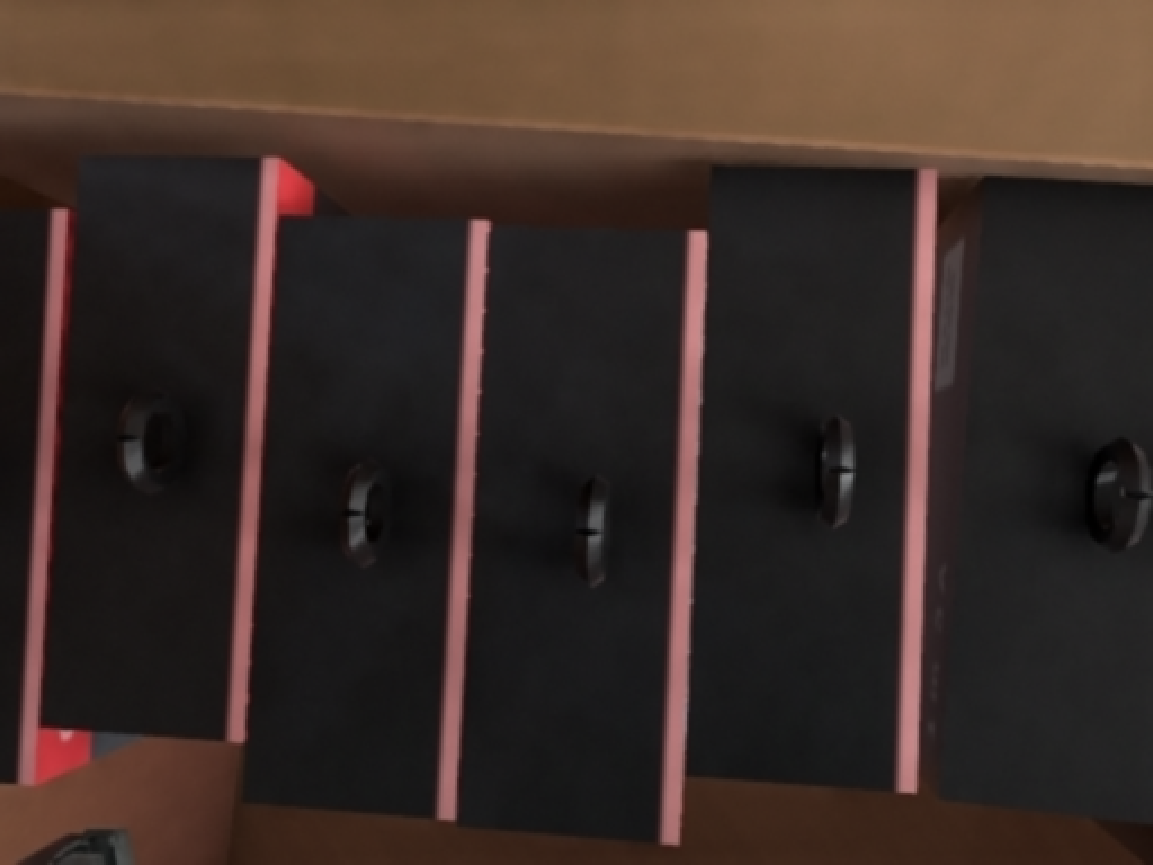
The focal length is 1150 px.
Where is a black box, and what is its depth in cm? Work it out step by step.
Location: (397, 501)
Edge pixels: (349, 810), (386, 216)
Apparent size = sqrt((386 - 349)**2 + (810 - 216)**2) = 595 px
Physical size ~ 7.6 cm
Distance = focal length * physical size / apparent size = 1150 * 7.6 / 595 = 14.7 cm
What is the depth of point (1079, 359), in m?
0.138
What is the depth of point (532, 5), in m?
0.122
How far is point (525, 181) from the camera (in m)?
0.167
